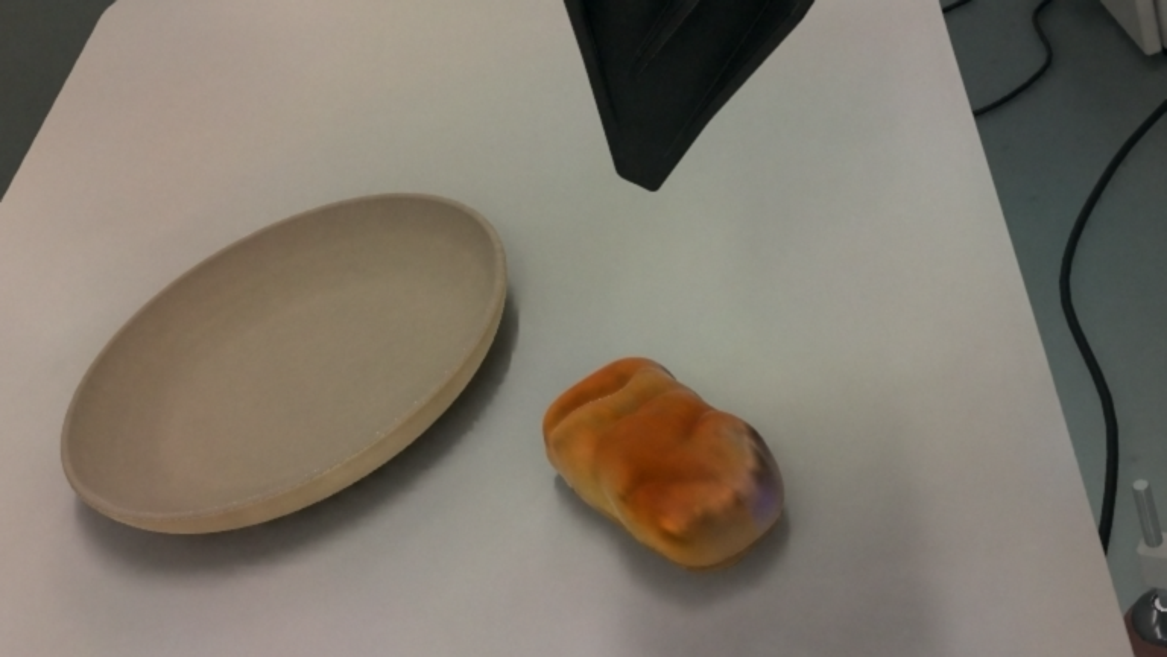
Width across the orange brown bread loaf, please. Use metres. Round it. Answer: Best guess: 0.06 m.
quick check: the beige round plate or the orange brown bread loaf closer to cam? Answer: The orange brown bread loaf, by the look of it.
